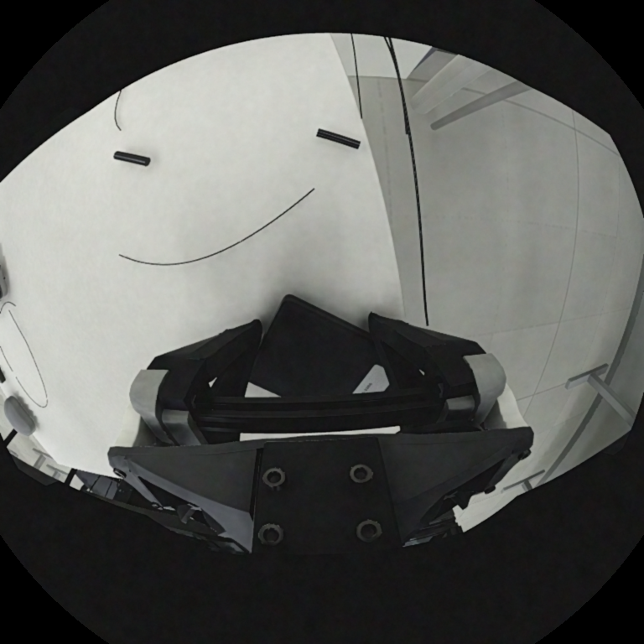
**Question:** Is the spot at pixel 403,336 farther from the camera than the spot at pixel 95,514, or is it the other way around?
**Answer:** The spot at pixel 403,336

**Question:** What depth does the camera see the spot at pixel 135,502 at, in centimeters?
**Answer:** 38.7 cm

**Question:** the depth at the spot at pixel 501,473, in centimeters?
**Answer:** 7.4 cm

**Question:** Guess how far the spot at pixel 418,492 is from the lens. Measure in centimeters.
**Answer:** 4.7 cm

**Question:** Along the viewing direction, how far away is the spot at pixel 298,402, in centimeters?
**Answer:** 8.7 cm

